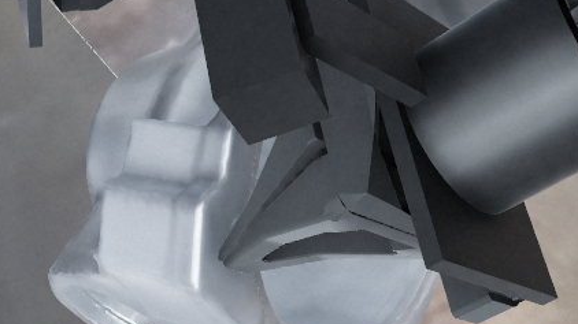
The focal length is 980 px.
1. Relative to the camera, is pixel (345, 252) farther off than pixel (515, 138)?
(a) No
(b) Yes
b
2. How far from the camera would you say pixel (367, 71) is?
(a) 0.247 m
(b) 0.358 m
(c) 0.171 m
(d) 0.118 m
a
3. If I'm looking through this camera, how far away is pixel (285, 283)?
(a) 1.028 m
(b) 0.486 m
b
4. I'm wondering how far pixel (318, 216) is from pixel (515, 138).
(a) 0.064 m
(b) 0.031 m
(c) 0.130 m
a
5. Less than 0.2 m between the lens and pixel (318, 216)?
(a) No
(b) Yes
a
